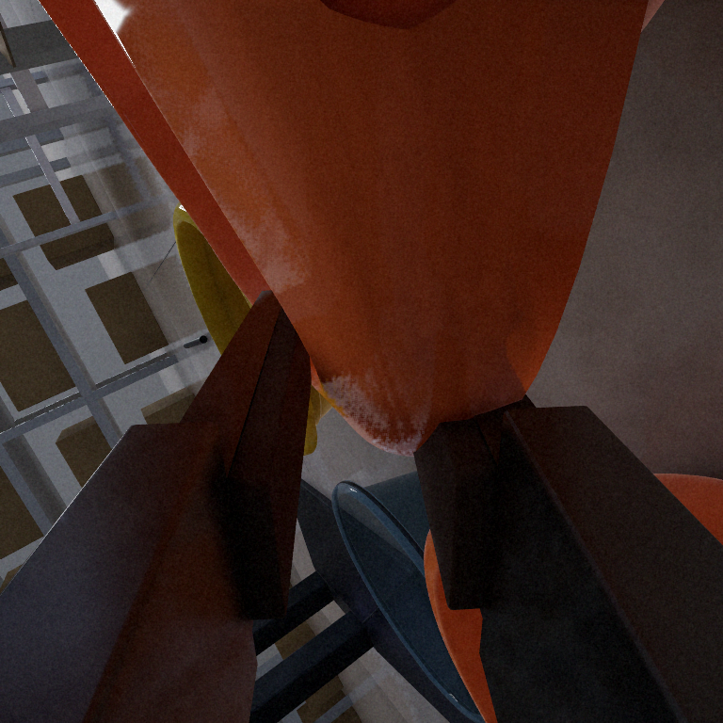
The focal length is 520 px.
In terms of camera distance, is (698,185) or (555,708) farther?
(698,185)

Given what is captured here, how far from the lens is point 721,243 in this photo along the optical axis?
22.3cm

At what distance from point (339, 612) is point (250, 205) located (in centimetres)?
202.1

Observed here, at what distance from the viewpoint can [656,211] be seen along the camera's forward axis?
24.0 centimetres

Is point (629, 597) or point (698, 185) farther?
point (698, 185)

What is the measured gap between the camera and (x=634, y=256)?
0.26m

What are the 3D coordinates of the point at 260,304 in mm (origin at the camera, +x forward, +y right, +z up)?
(75, -15, 8)

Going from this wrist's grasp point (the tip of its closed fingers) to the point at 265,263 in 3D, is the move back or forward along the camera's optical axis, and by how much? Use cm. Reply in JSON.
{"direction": "back", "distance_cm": 4.8}

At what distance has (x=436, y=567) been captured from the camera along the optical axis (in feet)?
0.99

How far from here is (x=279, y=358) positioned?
0.194 feet

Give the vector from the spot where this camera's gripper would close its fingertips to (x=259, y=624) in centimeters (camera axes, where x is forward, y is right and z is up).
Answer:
(105.2, -22.1, -57.6)

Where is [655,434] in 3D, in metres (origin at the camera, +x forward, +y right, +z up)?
(0.299, 0.169, -0.042)

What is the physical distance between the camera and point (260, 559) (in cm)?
4.2

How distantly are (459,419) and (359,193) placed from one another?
0.03 m

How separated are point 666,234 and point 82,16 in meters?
0.27

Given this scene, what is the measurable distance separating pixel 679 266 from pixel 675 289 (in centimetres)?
1.2

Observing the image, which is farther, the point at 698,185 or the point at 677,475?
the point at 677,475

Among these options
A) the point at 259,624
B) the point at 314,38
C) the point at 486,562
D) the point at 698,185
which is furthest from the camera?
the point at 259,624

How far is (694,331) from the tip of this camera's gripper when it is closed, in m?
0.23

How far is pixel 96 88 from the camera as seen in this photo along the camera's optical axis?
4.112 ft

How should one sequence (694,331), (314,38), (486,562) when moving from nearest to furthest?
1. (314,38)
2. (486,562)
3. (694,331)

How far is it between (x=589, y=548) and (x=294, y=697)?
1105mm

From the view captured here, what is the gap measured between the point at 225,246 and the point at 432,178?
0.20 metres

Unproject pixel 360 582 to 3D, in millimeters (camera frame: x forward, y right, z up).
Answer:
(990, -3, -419)

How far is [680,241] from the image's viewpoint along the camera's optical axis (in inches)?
9.35

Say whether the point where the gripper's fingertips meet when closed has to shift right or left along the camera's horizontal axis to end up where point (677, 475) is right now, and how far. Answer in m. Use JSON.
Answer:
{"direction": "right", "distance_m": 0.160}

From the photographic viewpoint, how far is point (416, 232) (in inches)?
0.88
